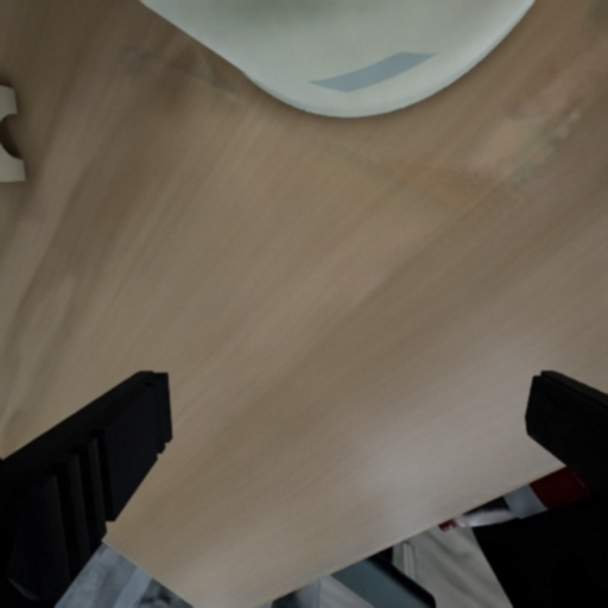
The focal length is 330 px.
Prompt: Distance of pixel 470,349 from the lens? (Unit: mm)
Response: 227mm.

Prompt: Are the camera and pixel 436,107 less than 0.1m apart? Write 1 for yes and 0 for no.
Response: 0

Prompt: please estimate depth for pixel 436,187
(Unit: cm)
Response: 19.3cm.

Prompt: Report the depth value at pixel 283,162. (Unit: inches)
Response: 8.1in.

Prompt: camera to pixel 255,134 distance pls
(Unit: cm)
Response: 20.3cm.

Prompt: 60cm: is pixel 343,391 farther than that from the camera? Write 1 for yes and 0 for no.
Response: 0

